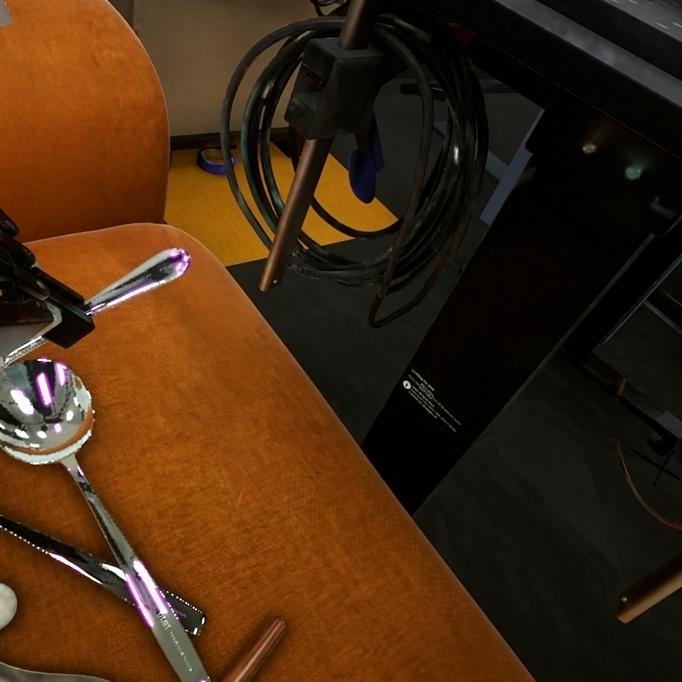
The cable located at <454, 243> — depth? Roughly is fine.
13 in.
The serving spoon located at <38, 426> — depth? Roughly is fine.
14 in.
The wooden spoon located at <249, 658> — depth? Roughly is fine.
12 in.
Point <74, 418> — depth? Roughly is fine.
15 in.
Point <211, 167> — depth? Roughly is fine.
56 in.
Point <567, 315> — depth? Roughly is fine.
14 in.
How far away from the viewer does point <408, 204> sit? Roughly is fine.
13 in.
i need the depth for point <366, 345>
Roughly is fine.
I'd say 46 in.
